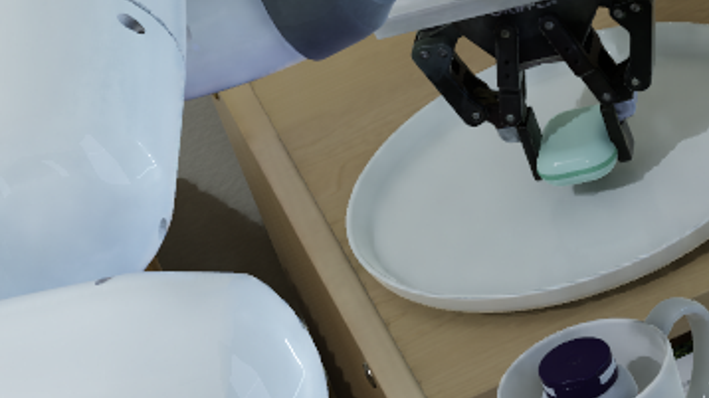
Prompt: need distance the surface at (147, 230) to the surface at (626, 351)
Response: 1.9 ft.

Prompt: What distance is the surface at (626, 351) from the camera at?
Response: 8.4 ft.

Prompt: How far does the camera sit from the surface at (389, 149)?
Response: 9.4 ft.

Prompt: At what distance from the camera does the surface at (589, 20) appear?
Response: 8.9 ft.

